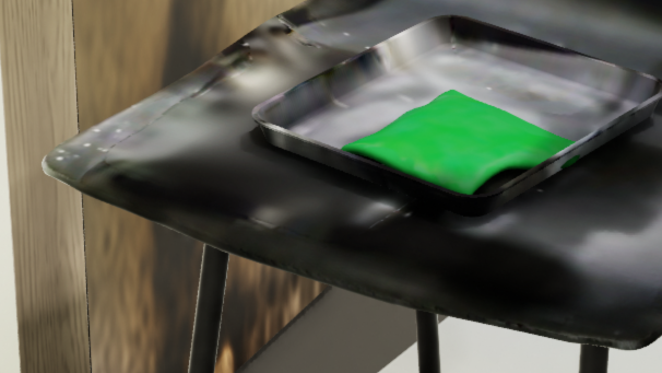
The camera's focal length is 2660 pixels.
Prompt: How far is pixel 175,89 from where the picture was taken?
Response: 178 centimetres

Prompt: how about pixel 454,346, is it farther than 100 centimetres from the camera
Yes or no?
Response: yes

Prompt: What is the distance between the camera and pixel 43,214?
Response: 183 centimetres

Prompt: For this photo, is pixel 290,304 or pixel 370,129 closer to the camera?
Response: pixel 370,129

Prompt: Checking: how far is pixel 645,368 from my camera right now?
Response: 236 centimetres

